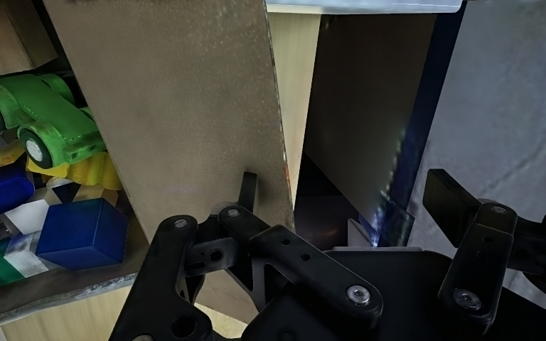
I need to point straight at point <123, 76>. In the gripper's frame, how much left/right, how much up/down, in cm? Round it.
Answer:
It's 12 cm left and 5 cm up.
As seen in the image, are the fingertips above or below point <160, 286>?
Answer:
In the image, the fingertips are above point <160, 286>.
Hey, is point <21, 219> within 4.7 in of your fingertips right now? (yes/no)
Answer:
No.
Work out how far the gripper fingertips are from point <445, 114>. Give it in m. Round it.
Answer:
Around 0.40 m to point <445, 114>.
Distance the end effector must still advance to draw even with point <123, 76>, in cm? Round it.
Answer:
Roughly 1 cm ahead of the tips.
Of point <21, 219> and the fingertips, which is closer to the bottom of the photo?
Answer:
Point <21, 219> is nearer the bottom of the photo than the fingertips.
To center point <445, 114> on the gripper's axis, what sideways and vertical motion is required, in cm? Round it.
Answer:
Shift 23 cm right and 5 cm down.
